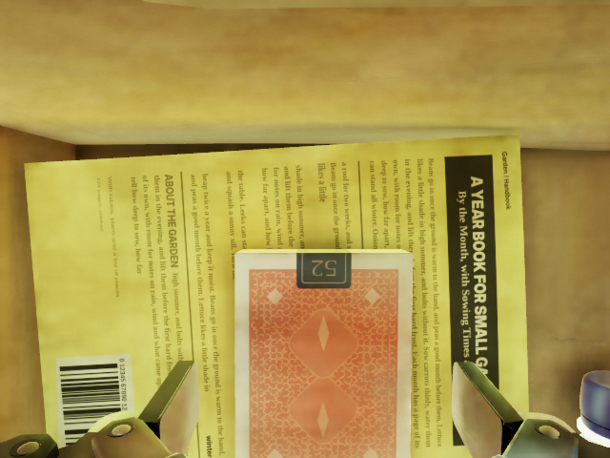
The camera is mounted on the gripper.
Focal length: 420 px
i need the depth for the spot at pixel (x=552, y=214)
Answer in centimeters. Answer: About 21.3 centimeters.
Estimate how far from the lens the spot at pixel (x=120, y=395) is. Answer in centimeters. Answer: About 17.4 centimeters.
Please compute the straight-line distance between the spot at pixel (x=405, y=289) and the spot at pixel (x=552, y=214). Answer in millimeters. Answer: About 112 millimeters.
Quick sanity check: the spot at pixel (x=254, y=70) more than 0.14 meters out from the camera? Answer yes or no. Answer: No.
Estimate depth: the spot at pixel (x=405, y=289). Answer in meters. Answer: About 0.153 meters.
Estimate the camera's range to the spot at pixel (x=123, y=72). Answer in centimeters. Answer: About 10.0 centimeters.
